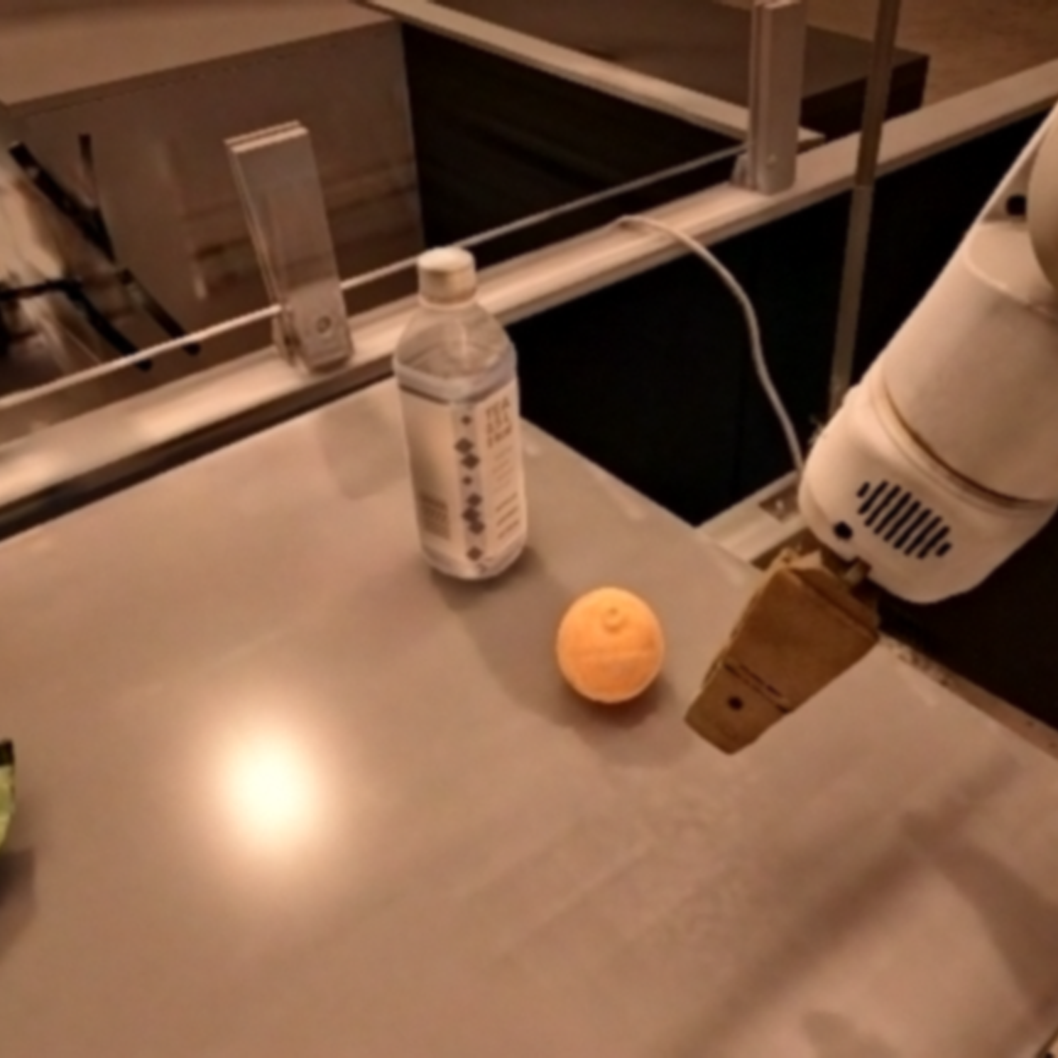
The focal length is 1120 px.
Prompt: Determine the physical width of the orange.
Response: around 5.8 centimeters

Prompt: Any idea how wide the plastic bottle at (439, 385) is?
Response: around 6.5 centimeters

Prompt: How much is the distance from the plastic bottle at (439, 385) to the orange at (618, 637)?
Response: around 16.3 centimeters

